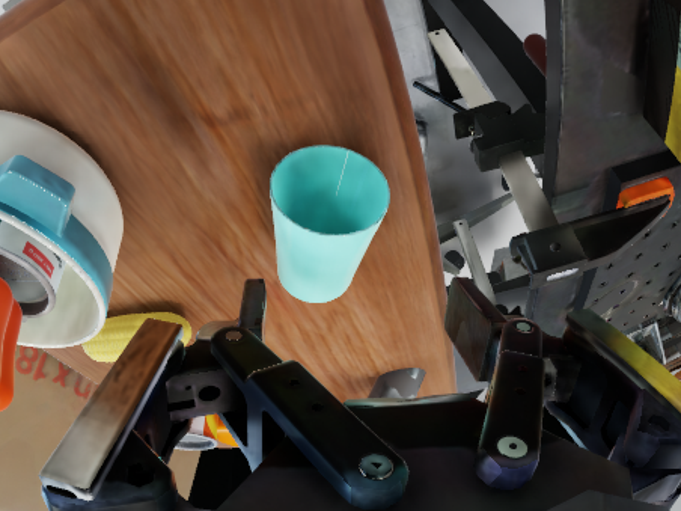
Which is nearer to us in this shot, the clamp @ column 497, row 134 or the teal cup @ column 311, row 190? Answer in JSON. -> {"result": "teal cup"}
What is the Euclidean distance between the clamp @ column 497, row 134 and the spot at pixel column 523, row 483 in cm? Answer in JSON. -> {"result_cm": 24.6}
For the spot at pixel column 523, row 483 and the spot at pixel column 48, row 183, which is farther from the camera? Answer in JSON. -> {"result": "spot at pixel column 48, row 183"}
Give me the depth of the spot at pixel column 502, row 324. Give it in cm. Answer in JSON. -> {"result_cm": 13.5}
